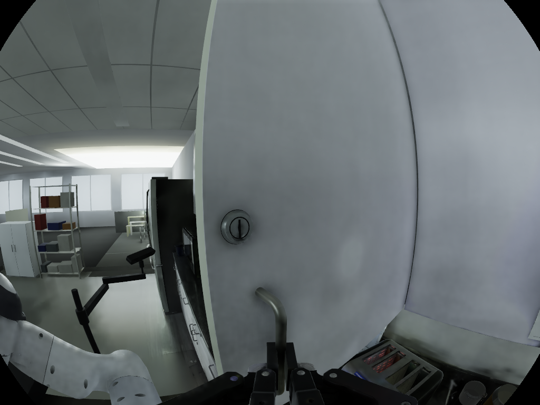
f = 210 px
does the surface at 387,383 sit further than 16 cm away from the lens
Answer: yes
The surface at 299,156 is less than 7 cm from camera, true?
Answer: no
What's the range from the camera to the surface at 321,242? (Unit: cm)
Answer: Maybe 18.6 cm.
How far does the surface at 321,242 sit from the surface at 299,156? (Unit: cm)
Answer: I'd say 7.8 cm.
What is the distance between the camera and the surface at 438,84? (Unit: cm)
Answer: The depth is 26.8 cm.
From the camera's point of view, is the surface at 374,266 or the surface at 259,397 farther away?
Answer: Farther: the surface at 374,266
